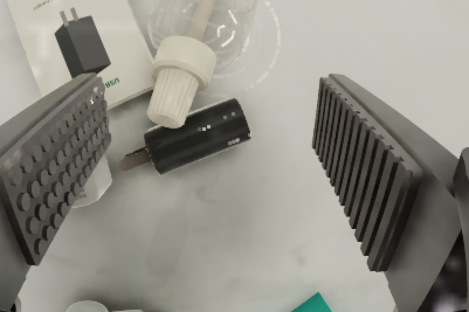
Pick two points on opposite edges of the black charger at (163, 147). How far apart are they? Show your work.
Real size ~ 6.0 cm
Endpoints: (119, 165), (245, 116)
Apparent size = sqrt((245 - 119)**2 + (165 - 116)**2) = 135 px
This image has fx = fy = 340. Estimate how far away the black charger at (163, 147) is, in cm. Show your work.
Depth = focal length * real size / apparent size = 340 * 6.0 / 135 = 15.1 cm
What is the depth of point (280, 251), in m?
0.196
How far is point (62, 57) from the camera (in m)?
0.138
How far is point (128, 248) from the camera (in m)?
0.187
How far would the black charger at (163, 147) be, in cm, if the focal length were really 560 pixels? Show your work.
Depth = focal length * real size / apparent size = 560 * 6.0 / 135 = 24.9 cm
